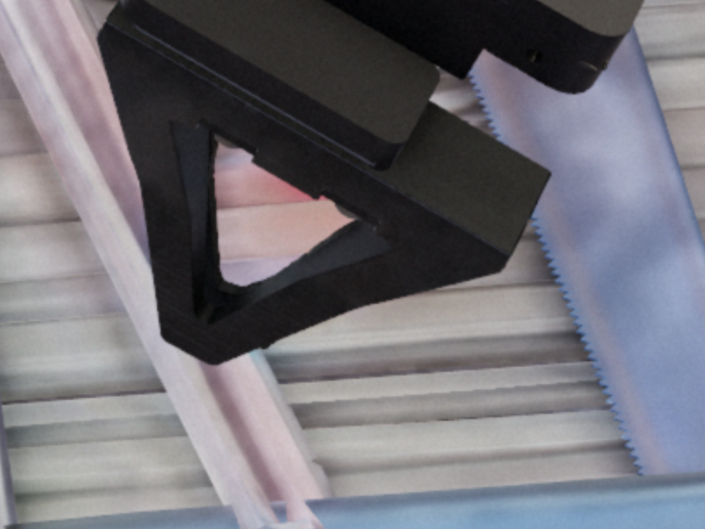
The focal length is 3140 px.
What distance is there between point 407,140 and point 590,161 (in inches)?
15.73

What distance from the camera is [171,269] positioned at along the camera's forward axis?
0.50 meters

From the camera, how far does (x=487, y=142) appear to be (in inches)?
18.28

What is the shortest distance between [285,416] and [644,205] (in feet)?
0.40

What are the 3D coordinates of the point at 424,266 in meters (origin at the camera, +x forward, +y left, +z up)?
(0.464, -0.011, 0.000)

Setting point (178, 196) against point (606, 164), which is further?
point (606, 164)

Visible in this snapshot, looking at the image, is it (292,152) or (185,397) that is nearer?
(292,152)

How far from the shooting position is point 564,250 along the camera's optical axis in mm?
828

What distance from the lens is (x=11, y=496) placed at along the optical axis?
0.76 m

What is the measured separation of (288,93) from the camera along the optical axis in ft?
1.47

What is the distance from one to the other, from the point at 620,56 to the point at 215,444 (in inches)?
7.54

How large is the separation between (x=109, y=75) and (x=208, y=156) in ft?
0.11

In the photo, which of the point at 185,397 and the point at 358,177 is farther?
the point at 185,397

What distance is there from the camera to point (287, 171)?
1.506ft

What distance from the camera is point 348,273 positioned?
0.48m

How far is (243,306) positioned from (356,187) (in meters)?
0.06

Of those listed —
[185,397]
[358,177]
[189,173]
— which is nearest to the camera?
[358,177]

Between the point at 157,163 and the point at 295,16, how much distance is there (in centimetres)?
3.7

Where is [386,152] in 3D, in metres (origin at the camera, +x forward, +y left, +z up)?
(0.449, -0.005, 0.016)

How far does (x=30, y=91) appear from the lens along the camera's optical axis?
0.86 meters

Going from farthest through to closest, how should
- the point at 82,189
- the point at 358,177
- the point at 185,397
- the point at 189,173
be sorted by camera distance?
1. the point at 82,189
2. the point at 185,397
3. the point at 189,173
4. the point at 358,177

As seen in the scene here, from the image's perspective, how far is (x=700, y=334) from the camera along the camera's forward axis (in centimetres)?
81.0

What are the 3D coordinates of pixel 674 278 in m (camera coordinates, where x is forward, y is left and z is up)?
(0.823, -0.084, -0.004)
